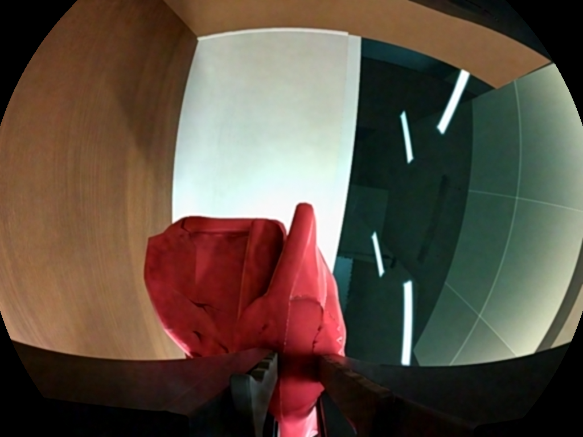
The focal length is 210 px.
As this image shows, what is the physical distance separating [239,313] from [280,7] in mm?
481

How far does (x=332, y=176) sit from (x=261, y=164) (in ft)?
0.463

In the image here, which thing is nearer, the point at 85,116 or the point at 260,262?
the point at 260,262

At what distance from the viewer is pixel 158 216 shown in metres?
0.402

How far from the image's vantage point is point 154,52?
25.2 centimetres

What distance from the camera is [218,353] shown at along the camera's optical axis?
13.6cm

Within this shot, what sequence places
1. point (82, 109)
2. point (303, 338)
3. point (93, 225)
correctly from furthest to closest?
1. point (93, 225)
2. point (82, 109)
3. point (303, 338)

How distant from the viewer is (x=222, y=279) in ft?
0.350

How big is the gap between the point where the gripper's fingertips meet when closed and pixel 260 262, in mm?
41

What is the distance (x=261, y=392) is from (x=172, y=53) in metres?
0.528

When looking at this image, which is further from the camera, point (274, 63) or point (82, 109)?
point (274, 63)

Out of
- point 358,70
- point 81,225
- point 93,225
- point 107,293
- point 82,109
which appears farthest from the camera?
point 358,70

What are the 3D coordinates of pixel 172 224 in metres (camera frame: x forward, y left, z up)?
(0.128, 0.081, -0.004)

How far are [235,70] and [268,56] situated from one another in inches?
3.05

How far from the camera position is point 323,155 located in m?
0.387

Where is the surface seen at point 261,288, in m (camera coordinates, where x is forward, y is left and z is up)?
(0.066, 0.010, -0.023)

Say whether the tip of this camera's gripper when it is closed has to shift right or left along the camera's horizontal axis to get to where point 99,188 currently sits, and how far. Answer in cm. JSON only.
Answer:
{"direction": "left", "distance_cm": 30.6}

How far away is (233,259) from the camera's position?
0.106 meters

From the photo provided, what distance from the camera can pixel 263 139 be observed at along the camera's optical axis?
0.395m

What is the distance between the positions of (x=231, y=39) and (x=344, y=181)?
0.425m

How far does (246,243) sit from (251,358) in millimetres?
71

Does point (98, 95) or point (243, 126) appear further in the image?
point (243, 126)

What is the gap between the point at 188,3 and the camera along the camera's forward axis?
0.221 metres

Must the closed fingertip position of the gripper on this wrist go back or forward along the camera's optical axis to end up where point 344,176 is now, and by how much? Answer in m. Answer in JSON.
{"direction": "forward", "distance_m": 0.325}

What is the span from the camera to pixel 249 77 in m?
0.370

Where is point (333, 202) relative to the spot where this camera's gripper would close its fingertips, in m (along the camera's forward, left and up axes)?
(0.338, -0.081, 0.085)

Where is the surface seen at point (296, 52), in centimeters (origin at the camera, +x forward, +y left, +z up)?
(34.7, -1.1, 34.9)
